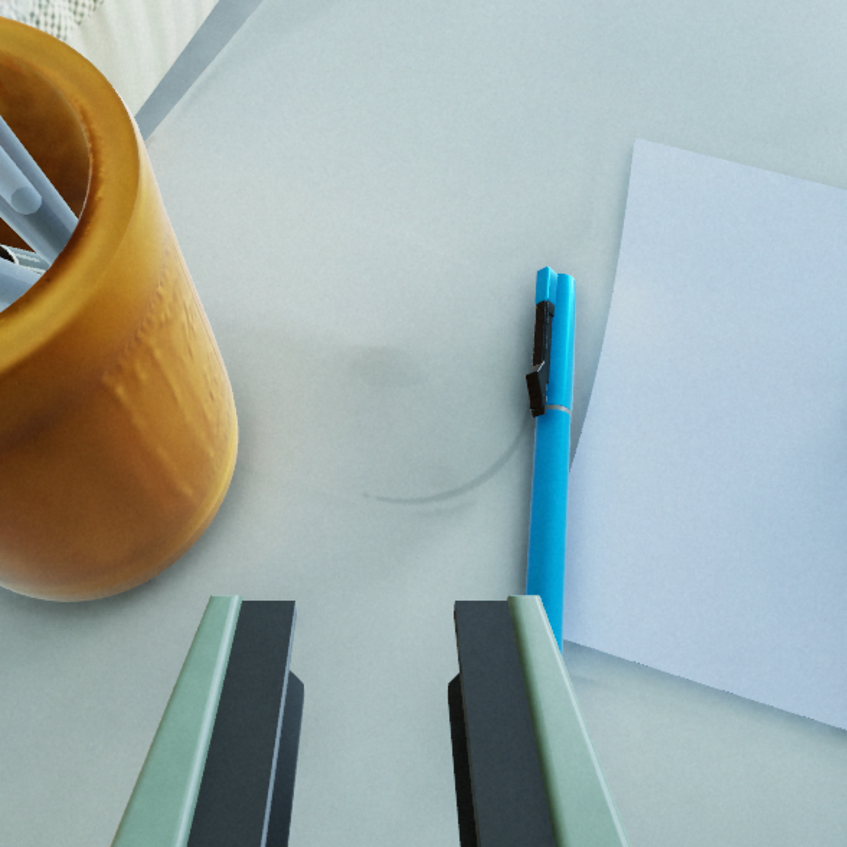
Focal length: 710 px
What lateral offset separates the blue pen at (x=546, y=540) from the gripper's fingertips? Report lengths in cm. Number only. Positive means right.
4.8

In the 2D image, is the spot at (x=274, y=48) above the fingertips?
yes

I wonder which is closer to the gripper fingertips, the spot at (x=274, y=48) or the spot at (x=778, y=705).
spot at (x=778, y=705)

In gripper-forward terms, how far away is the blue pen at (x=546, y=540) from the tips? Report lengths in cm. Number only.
8.6

